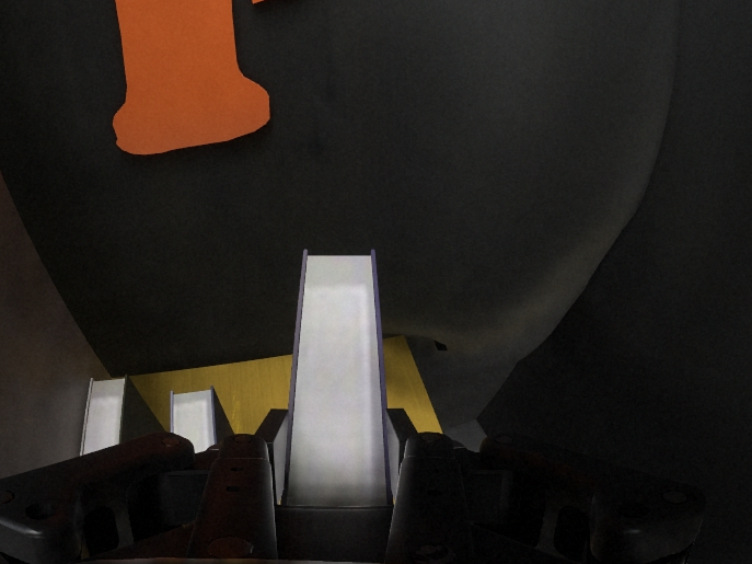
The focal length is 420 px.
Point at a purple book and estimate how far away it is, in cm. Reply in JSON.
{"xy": [336, 317], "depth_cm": 17.8}
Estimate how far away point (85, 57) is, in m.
0.31
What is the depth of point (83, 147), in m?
0.37
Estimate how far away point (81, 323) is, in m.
0.50
